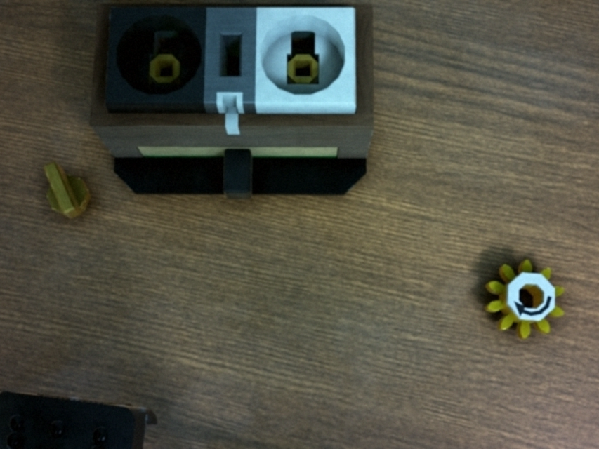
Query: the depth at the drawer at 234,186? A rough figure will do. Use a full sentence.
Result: Along the camera's viewing axis, the drawer at 234,186 is 42 cm out.
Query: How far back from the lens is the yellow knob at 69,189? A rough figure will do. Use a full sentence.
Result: Seen from the camera, the yellow knob at 69,189 lies at a depth of 43 cm.
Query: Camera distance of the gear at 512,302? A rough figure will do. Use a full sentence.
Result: Seen from the camera, the gear at 512,302 lies at a depth of 41 cm.
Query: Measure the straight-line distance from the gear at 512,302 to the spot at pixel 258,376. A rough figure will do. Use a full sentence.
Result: The segment joining the gear at 512,302 and the spot at pixel 258,376 has a length of 13 cm.
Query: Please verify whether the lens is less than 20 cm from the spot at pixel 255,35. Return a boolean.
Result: false
